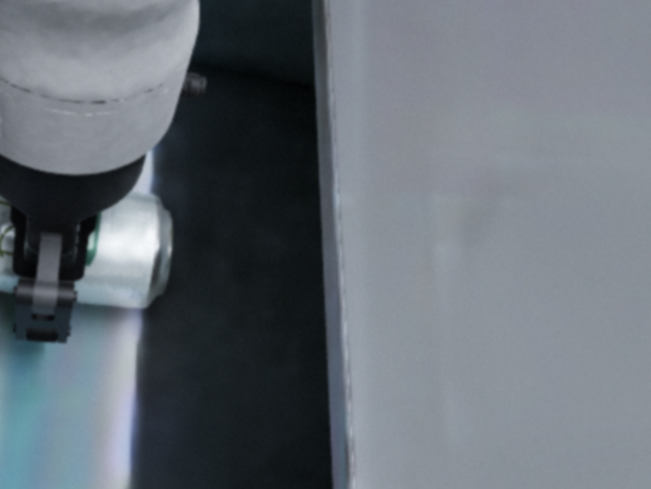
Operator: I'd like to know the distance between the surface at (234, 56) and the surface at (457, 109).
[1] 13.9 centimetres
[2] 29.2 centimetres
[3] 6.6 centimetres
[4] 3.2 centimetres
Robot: 2
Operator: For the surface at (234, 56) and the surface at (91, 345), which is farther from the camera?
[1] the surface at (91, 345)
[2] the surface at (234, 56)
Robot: 2
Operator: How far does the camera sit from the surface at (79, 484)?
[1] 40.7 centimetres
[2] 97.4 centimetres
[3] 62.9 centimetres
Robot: 1
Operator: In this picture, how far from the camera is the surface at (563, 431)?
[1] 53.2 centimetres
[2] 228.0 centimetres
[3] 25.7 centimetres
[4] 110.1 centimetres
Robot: 3
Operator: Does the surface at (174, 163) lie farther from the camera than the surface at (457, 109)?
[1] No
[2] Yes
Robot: 2
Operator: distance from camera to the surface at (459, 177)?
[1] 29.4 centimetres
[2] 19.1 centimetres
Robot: 1
